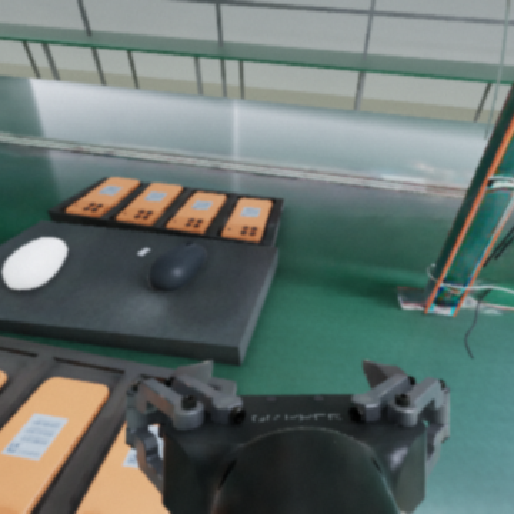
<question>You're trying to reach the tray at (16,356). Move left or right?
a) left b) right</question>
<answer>a</answer>
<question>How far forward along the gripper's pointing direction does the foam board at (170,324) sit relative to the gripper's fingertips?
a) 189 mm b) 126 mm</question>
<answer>a</answer>
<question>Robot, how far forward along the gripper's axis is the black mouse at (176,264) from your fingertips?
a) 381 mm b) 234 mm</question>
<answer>b</answer>
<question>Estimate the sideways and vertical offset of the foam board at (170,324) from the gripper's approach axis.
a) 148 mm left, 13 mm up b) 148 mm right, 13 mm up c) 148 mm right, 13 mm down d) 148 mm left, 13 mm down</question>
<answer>d</answer>
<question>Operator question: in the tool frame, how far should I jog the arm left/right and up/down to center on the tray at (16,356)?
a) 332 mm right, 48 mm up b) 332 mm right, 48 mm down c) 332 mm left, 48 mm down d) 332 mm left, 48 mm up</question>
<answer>c</answer>
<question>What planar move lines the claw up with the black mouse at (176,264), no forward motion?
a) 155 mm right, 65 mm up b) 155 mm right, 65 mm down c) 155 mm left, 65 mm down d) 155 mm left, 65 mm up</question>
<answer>d</answer>
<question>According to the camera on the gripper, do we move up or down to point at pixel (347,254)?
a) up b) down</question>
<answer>a</answer>
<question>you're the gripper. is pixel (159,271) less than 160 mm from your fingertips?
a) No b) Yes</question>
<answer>a</answer>
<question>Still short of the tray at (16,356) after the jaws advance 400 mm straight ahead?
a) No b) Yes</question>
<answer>a</answer>
